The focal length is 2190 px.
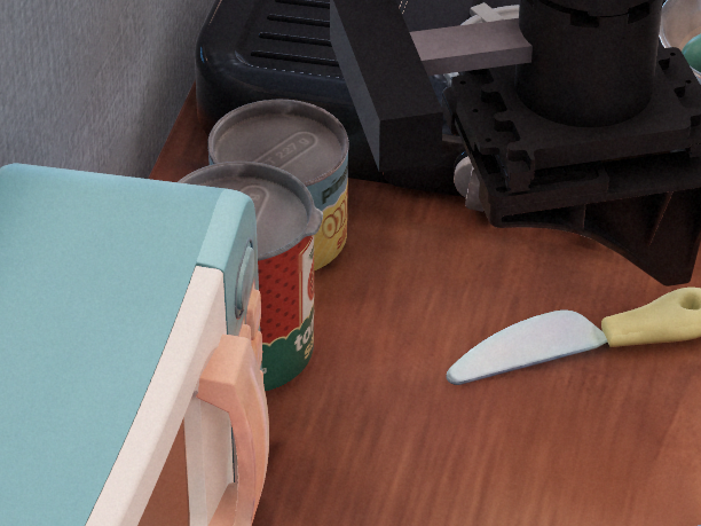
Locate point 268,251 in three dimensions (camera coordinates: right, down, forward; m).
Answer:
(-0.035, -0.005, 0.932)

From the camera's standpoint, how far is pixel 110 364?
76.9 centimetres

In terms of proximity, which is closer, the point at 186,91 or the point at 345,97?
the point at 345,97

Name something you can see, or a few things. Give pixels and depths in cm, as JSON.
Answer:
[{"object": "toy knife", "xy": [669, 323], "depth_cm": 99.3}]

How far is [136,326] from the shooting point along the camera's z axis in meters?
0.784

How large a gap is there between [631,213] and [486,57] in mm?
103

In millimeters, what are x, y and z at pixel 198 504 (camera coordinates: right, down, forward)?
(-59, 94, 854)

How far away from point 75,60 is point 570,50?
0.231 meters

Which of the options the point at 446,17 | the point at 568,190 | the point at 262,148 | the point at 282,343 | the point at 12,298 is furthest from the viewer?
the point at 446,17

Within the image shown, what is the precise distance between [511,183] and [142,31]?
263 mm

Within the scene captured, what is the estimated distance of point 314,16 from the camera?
3.667ft

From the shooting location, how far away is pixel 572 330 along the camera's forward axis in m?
0.999

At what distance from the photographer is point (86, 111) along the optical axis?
991mm

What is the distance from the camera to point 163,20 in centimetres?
109.5

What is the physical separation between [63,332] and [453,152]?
1.055 ft

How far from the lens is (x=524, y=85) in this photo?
35.02 inches

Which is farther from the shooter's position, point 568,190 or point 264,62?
point 264,62

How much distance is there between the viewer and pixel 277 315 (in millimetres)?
945
